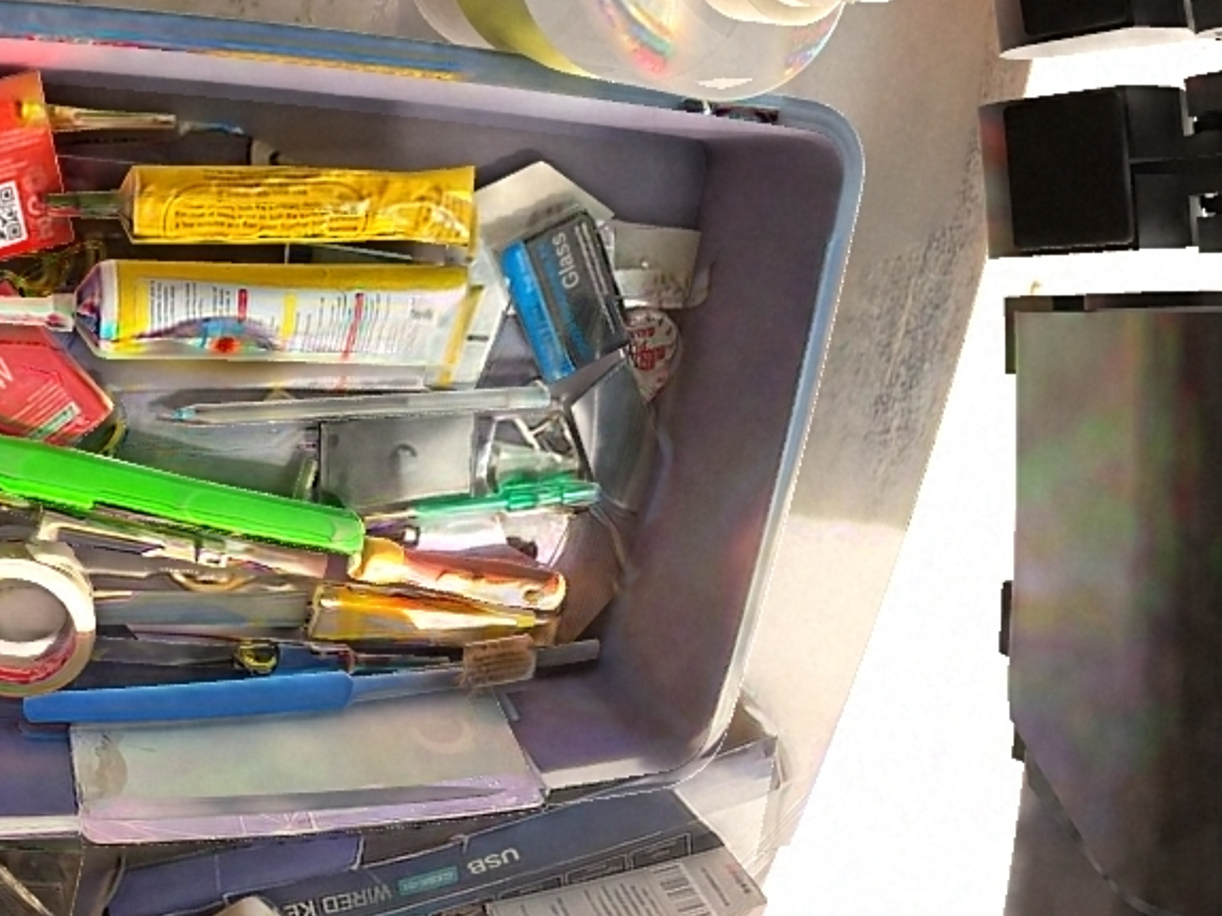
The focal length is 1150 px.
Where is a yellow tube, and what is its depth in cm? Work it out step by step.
Pixel: (247, 213)
Edges: (47, 206), (471, 206)
Apparent span = 471 - 47 = 424 px
Actual span ≈ 12.6 cm
Distance from the camera = focal length * actual span / apparent span = 1150 * 12.6 / 424 = 34.2 cm
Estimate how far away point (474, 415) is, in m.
0.39
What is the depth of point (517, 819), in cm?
42.1
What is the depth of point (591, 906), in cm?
42.1
